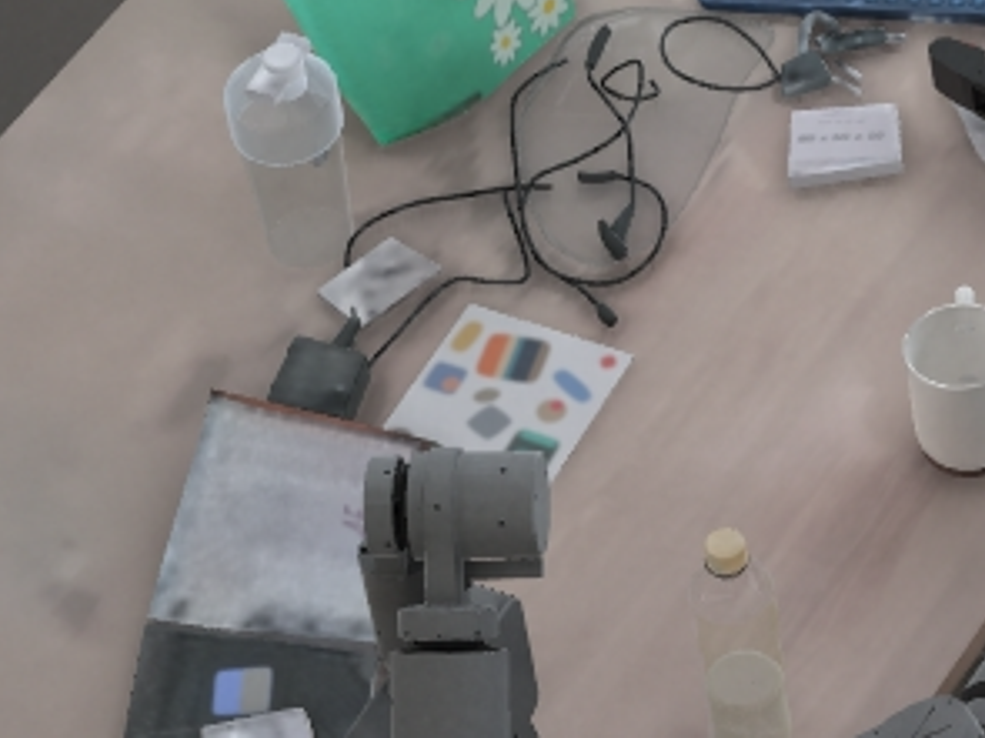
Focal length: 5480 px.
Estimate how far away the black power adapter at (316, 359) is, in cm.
438.4
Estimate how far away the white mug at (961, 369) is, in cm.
413.2
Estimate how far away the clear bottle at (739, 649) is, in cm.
389.5
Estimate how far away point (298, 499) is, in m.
4.15
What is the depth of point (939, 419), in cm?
410.4
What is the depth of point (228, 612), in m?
4.09
